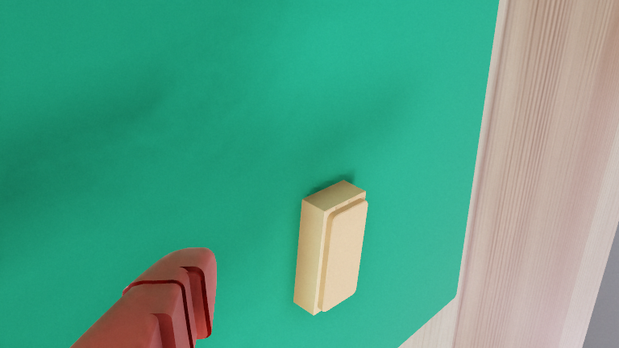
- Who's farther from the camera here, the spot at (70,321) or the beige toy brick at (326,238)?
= beige toy brick at (326,238)
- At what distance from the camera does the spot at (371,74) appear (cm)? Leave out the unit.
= 18.0
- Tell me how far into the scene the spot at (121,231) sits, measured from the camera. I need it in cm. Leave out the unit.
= 13.9
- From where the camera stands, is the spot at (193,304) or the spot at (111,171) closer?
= spot at (193,304)
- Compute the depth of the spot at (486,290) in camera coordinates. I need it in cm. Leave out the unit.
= 32.8
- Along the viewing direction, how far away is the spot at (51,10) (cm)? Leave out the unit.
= 11.1
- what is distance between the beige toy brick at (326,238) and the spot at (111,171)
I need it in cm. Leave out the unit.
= 6.4
